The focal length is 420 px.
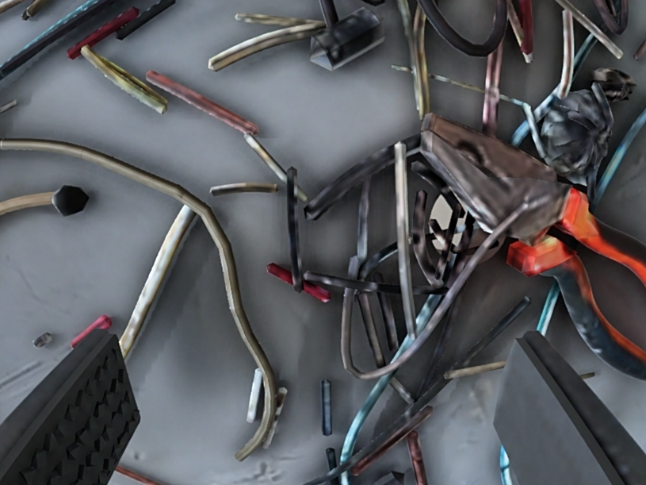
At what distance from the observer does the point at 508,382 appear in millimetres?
79

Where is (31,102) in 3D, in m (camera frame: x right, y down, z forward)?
(-0.127, -0.060, 0.142)

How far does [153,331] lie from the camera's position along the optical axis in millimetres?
166

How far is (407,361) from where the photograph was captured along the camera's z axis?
17.5 centimetres

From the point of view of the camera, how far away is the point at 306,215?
0.503ft

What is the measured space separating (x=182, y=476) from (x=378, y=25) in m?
0.224

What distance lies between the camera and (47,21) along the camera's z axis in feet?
0.443

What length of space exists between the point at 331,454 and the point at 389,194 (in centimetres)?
12.2

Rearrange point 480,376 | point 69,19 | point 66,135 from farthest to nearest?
point 480,376 → point 66,135 → point 69,19

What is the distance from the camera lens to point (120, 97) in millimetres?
145

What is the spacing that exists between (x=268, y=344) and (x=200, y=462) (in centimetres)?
7.8

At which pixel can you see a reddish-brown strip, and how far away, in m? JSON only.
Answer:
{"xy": [422, 479], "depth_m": 0.186}

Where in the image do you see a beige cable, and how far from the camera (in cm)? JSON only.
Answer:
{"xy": [70, 200], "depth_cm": 14.1}

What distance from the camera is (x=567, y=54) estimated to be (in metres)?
0.141

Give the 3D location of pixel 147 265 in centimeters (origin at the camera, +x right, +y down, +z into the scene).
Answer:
(-7.2, 0.9, 16.0)

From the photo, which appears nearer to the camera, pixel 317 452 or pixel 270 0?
pixel 270 0

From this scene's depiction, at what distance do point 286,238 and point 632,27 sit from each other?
0.198 metres

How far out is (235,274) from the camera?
15.0cm

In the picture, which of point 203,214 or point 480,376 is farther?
point 480,376
